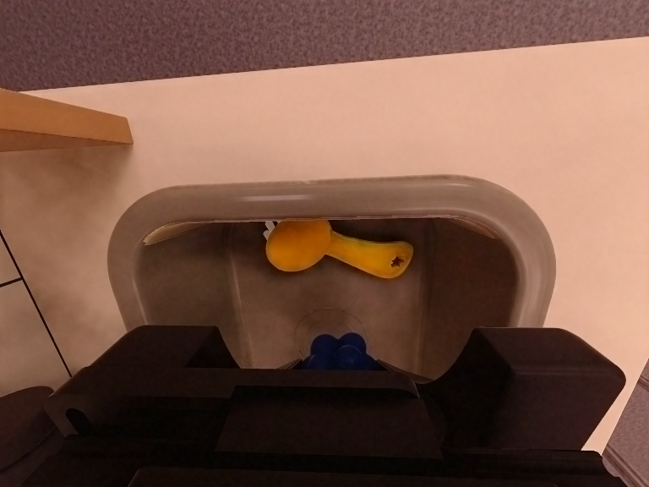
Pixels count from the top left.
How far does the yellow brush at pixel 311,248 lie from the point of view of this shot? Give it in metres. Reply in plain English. The range from the camera to the yellow brush at pixel 311,248 is 0.129 m.
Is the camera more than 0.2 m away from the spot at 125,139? no
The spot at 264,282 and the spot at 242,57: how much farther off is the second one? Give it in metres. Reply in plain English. The spot at 242,57 is more remote from the camera than the spot at 264,282 by 0.454 m.
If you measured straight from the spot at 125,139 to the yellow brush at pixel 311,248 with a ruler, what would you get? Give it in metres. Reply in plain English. The 3D distance between the spot at 125,139 and the yellow brush at pixel 311,248 comes to 0.089 m.
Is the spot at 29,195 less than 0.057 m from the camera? no
